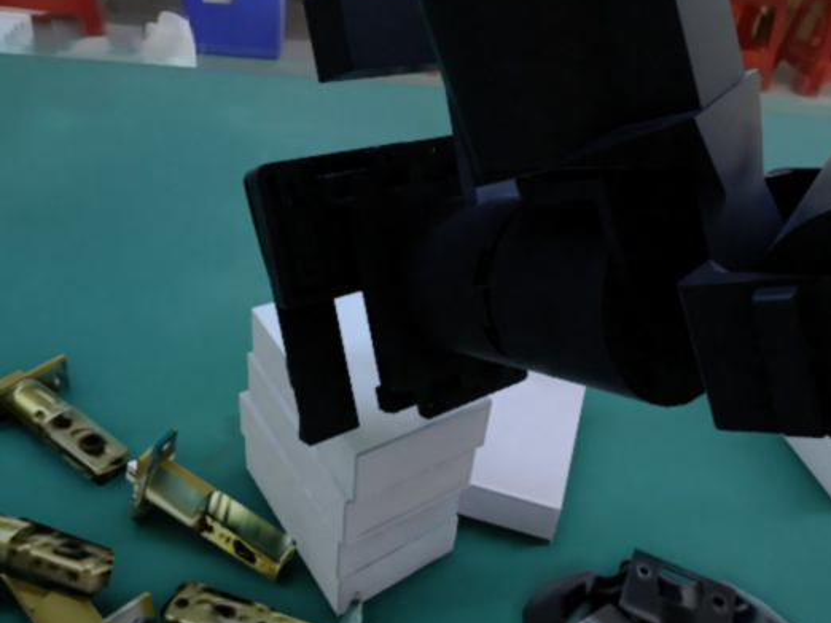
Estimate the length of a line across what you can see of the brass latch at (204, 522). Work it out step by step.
Physical span ≈ 8.3 cm
Opposite edges: (136, 459), (256, 570)
Apparent span = √((256 - 136)² + (570 - 459)²) = 163 px
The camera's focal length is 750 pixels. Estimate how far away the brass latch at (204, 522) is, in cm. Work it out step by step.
Distance = focal length × physical span / apparent span = 750 × 8.3 / 163 = 38.2 cm
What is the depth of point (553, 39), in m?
0.167
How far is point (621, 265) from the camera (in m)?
0.178
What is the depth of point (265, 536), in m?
0.384
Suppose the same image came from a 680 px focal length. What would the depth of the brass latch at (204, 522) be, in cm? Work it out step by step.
Distance = focal length × physical span / apparent span = 680 × 8.3 / 163 = 34.6 cm
